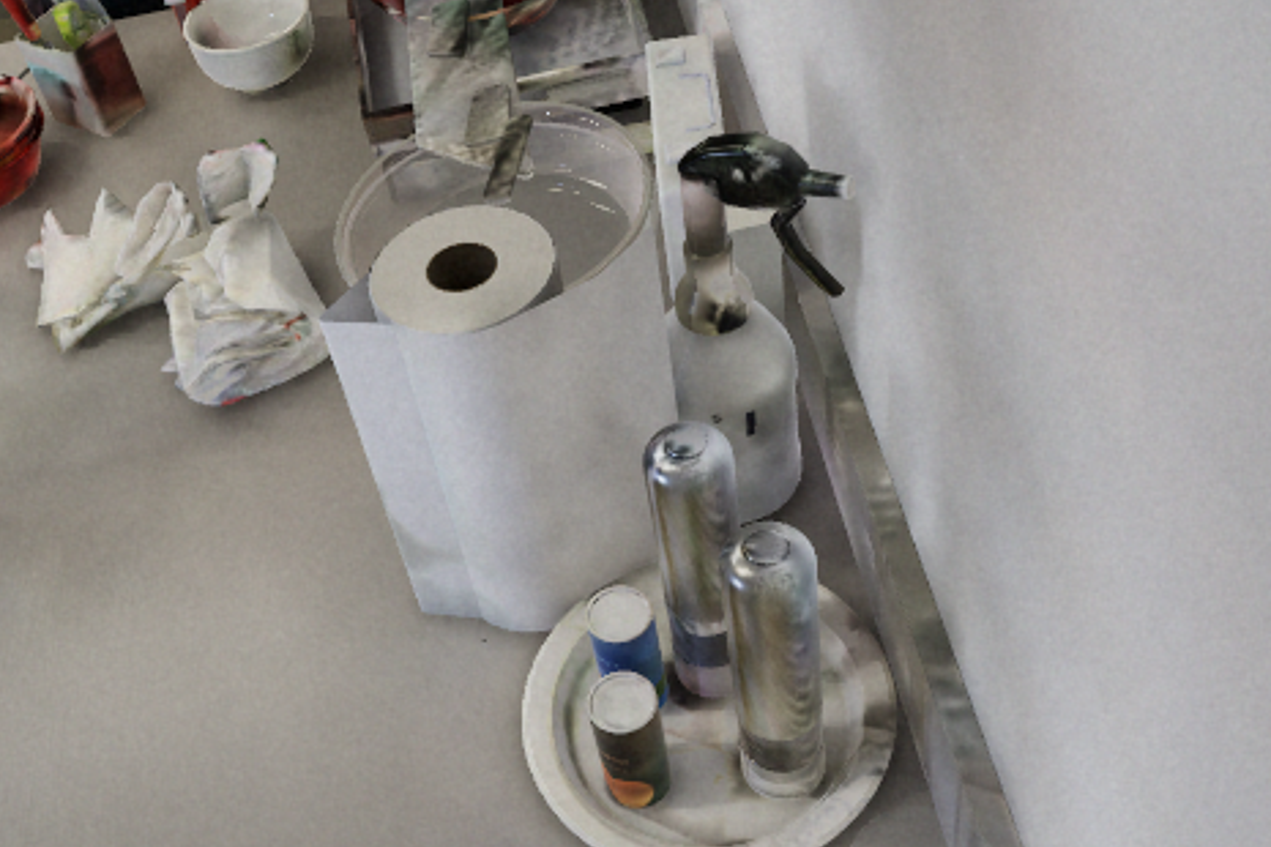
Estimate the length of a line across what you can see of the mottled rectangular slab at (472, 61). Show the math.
Actual size: about 9.2 cm
Edges: (410, 67), (513, 58)
Apparent size = sqrt((513 - 410)^2 + (67 - 58)^2) = 103 px
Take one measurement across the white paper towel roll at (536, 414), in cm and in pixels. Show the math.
Actual size: about 19.8 cm
Edges: (361, 436), (675, 397)
Apparent size = sqrt((675 - 361)^2 + (436 - 397)^2) = 316 px
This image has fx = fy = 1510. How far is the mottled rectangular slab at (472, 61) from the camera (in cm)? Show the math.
Distance from the camera = focal length * actual size / apparent size = 1510 * 9.2 / 103 = 134.9 cm
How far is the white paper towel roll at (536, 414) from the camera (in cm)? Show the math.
Distance from the camera = focal length * actual size / apparent size = 1510 * 19.8 / 316 = 94.6 cm
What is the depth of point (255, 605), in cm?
107.7
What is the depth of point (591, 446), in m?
0.922
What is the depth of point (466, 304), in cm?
83.7
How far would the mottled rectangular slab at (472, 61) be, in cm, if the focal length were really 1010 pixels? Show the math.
Distance from the camera = focal length * actual size / apparent size = 1010 * 9.2 / 103 = 90.2 cm
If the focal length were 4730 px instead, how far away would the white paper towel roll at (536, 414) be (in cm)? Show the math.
Distance from the camera = focal length * actual size / apparent size = 4730 * 19.8 / 316 = 296.4 cm
